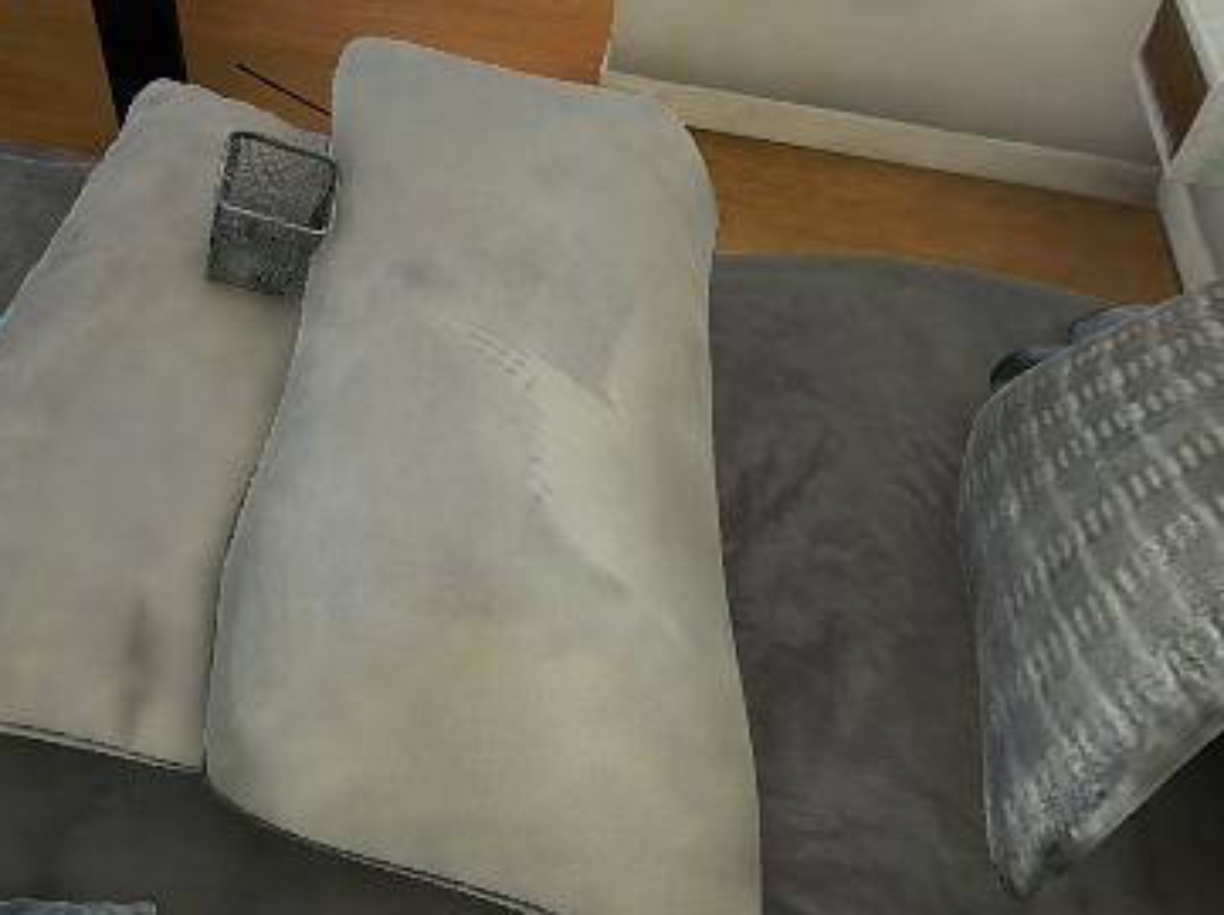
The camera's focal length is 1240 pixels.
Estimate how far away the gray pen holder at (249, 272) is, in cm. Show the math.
Actual span ~ 13.6 cm
Edges: (252, 294), (290, 142)
Apparent span = sqrt((290 - 252)**2 + (294 - 142)**2) = 157 px
Distance = focal length * actual span / apparent span = 1240 * 13.6 / 157 = 107.4 cm
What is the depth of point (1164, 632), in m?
0.784
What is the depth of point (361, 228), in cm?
101.4
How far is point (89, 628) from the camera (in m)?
0.865
